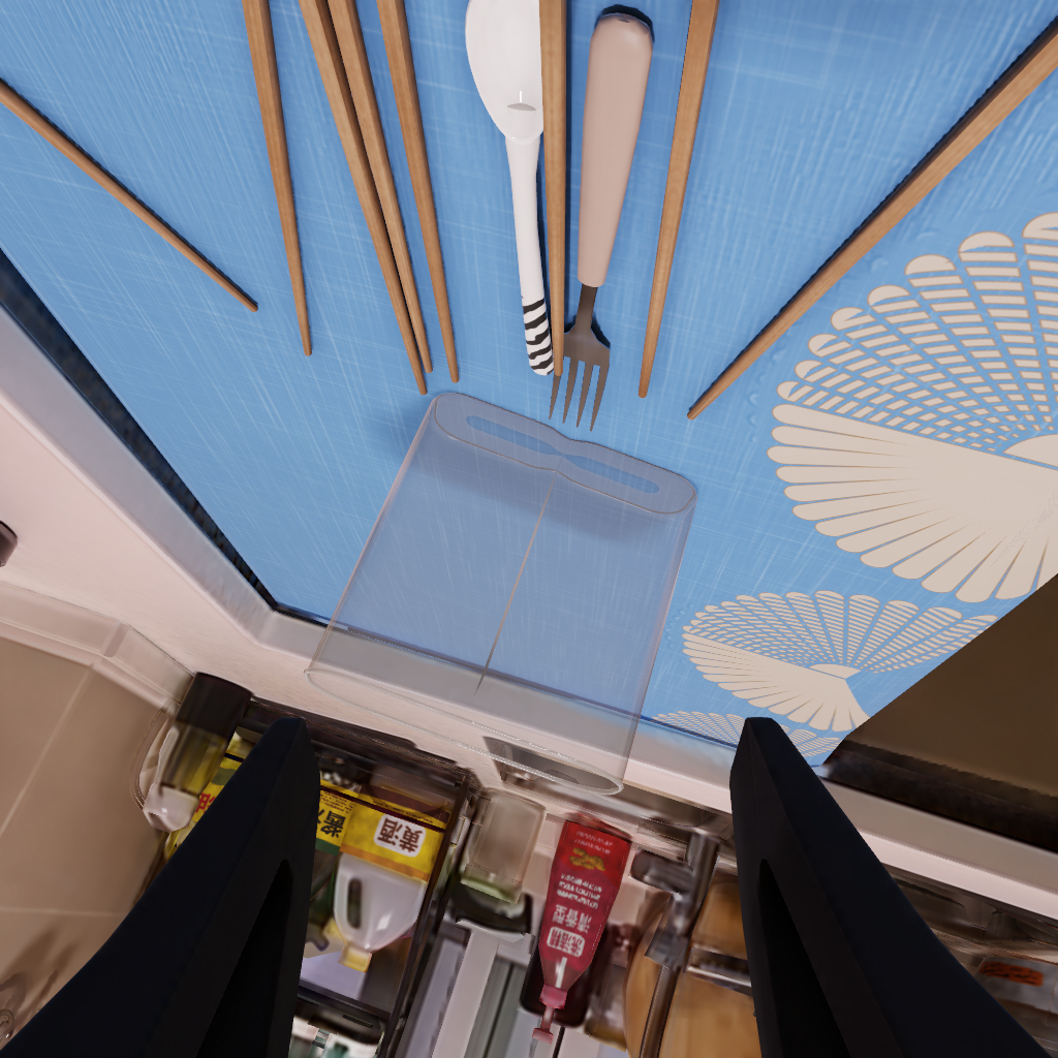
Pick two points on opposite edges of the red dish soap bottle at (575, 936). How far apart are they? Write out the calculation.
Actual size ≈ 7.9 cm
Opposite edges: (541, 927), (598, 943)
Apparent size = √((598 − 541)² + (943 − 927)²) = 59 px
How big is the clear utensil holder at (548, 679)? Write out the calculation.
Actual size ≈ 15.3 cm
Opposite edges: (457, 745), (572, 439)
Apparent size = √((572 − 457)² + (745 − 439)²) = 327 px
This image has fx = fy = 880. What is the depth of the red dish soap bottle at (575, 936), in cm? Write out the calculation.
Depth = focal length × actual size / apparent size = 880 × 7.9 / 59 = 117.8 cm
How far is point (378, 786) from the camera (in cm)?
119.0
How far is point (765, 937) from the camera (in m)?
0.095
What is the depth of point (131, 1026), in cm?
6.4
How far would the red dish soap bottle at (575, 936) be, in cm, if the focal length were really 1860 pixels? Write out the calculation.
Depth = focal length × actual size / apparent size = 1860 × 7.9 / 59 = 249.1 cm
